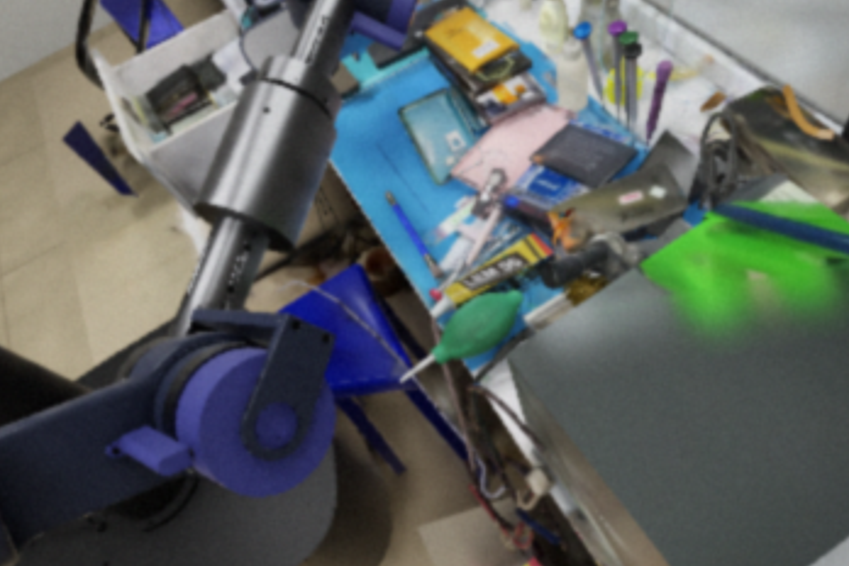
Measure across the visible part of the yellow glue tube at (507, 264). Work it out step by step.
Actual span ~ 12.5 cm
Endpoints: (449, 302), (543, 242)
Span in pixels = sqrt((543 - 449)**2 + (302 - 242)**2) = 112 px
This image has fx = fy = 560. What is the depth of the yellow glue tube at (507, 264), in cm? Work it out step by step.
Distance = focal length * actual span / span in pixels = 560 * 12.5 / 112 = 62.5 cm
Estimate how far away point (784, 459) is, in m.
0.297
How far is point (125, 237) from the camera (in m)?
1.831
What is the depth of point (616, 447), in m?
0.318
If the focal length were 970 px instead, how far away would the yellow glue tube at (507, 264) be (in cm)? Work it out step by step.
Distance = focal length * actual span / span in pixels = 970 * 12.5 / 112 = 108.3 cm
